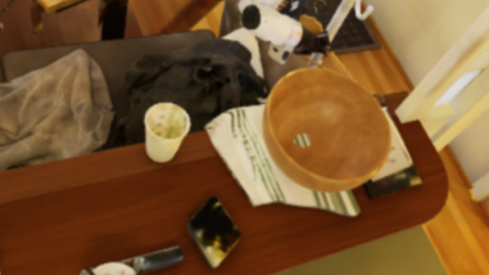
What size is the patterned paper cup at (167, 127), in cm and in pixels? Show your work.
True span ≈ 12.0 cm
Endpoints: (167, 102), (167, 160)
Span in the image = 160 - 102 = 58 px
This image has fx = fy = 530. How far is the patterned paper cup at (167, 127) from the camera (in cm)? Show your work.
Distance from the camera = focal length * true span / span in the image = 530 * 12.0 / 58 = 109.7 cm
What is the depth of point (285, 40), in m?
1.536
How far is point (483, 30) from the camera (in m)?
1.061
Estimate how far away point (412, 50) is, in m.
2.895
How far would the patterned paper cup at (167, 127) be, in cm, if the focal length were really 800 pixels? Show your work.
Distance from the camera = focal length * true span / span in the image = 800 * 12.0 / 58 = 165.5 cm
